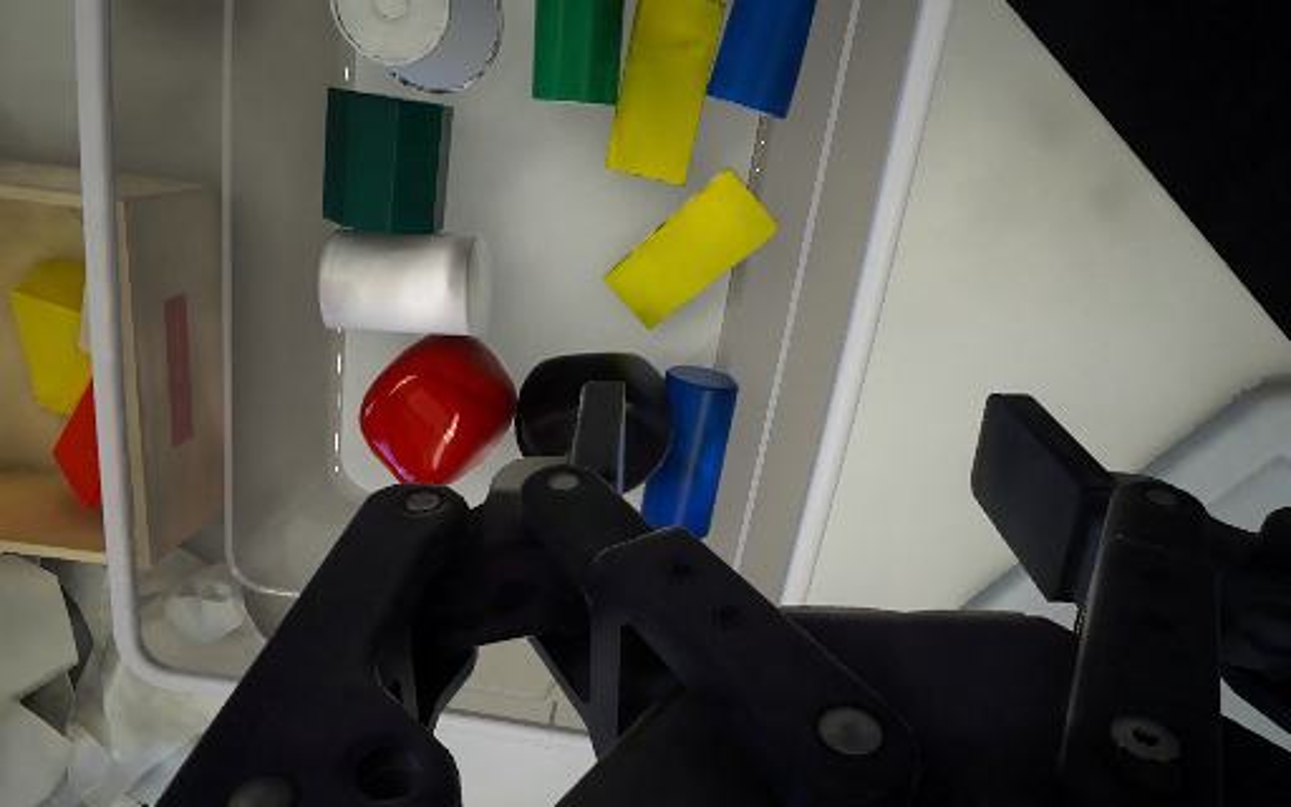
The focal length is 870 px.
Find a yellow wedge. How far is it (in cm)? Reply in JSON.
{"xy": [714, 223], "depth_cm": 30.4}
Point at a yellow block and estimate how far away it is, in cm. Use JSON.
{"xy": [659, 114], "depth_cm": 29.9}
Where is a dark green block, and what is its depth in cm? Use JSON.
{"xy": [407, 177], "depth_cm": 29.1}
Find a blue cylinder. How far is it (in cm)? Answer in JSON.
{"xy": [740, 64], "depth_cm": 28.3}
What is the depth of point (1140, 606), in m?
0.09
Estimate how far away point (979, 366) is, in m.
0.34
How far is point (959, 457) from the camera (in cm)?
35.2
